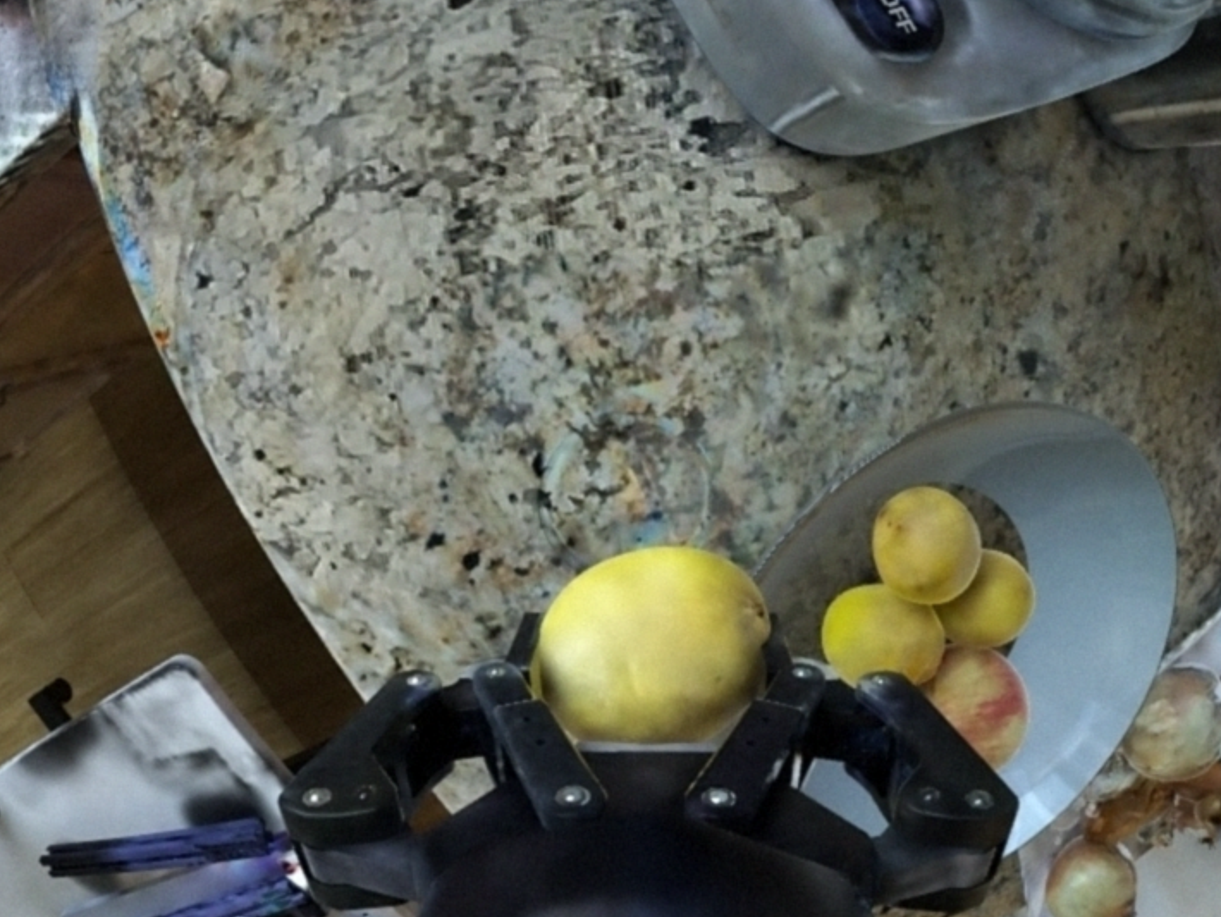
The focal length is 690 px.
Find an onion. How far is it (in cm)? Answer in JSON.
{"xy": [1106, 898], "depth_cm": 43.1}
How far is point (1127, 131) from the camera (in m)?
0.31
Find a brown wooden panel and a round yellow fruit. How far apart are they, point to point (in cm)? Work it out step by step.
Brown wooden panel: at (73, 312), depth: about 57.3 cm
Round yellow fruit: at (922, 563), depth: about 31.4 cm
Gap in the image plane: about 83.2 cm
Depth gap = 57.3 - 31.4 = 25.9 cm
Total distance = sqrt(gap in the image plane^2 + depth gap^2) = sqrt(83.2^2 + 25.9^2) = 87.1 cm
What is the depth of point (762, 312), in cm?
33.3
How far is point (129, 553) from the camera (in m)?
1.17
